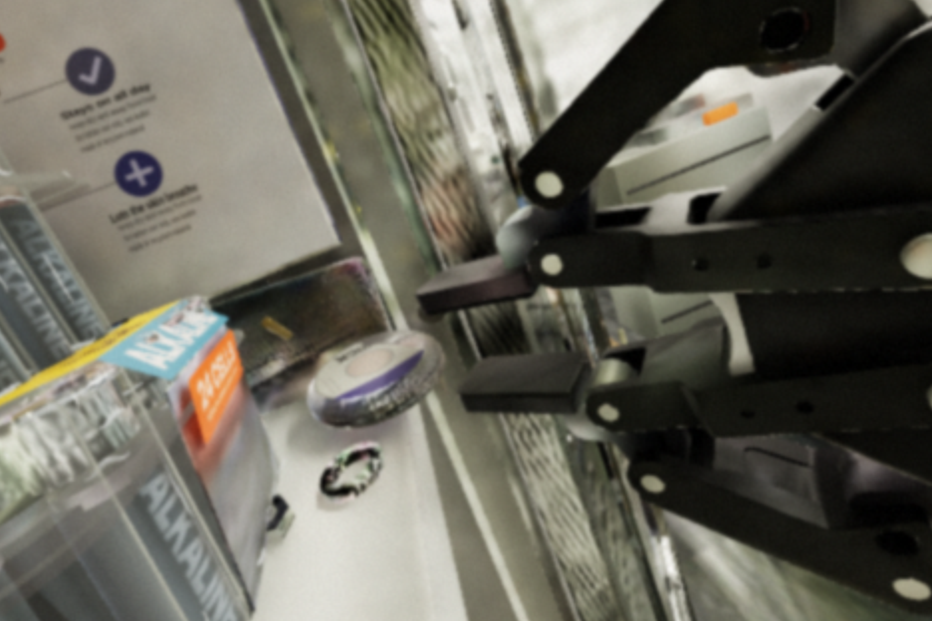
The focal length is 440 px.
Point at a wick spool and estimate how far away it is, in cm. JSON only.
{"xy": [401, 357], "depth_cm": 13.3}
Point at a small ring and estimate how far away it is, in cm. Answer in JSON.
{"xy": [343, 492], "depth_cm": 9.8}
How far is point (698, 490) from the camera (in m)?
0.103
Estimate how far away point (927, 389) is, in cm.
7.1
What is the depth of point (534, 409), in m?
0.120
